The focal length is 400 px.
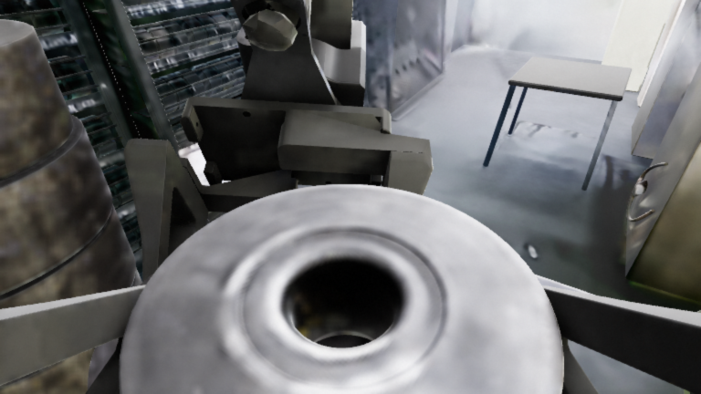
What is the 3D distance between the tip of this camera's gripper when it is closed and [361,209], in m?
0.030

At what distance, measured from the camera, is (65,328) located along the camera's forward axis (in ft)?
0.235

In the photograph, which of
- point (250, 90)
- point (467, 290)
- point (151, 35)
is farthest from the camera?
point (151, 35)

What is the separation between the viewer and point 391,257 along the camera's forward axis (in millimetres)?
106

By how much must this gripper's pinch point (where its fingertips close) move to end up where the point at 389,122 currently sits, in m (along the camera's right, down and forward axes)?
(0.021, -0.066, 0.083)

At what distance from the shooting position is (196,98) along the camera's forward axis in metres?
0.192

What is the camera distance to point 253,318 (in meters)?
0.089

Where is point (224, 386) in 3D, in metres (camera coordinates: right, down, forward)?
(-0.024, 0.036, 0.075)

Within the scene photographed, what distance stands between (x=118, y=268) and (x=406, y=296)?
6.01 inches

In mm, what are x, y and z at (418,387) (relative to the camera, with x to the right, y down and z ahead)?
(13, 36, 75)

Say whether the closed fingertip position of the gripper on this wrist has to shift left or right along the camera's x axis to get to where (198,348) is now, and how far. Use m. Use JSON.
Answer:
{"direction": "left", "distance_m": 0.030}

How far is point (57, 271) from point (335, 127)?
0.128 meters

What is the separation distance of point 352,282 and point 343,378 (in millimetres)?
36

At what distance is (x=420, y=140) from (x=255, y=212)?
94 millimetres

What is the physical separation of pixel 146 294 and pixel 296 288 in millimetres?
36

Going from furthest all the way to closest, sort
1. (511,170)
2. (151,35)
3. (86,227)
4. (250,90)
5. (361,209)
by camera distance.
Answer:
(511,170) > (151,35) > (250,90) > (86,227) > (361,209)

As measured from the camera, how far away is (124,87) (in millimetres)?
1203

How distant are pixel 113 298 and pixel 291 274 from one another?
0.040m

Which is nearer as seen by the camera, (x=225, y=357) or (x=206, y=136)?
(x=225, y=357)

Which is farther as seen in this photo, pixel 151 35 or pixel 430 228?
pixel 151 35

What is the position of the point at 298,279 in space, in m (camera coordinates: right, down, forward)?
(-0.013, 0.021, 0.103)

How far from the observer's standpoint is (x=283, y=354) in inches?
3.22

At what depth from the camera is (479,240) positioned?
0.110 meters

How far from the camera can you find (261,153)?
220 millimetres

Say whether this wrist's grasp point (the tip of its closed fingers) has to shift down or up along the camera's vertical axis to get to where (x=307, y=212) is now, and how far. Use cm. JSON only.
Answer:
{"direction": "up", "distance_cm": 2.5}

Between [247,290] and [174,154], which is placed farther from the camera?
[174,154]

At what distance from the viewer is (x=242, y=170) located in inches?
9.23
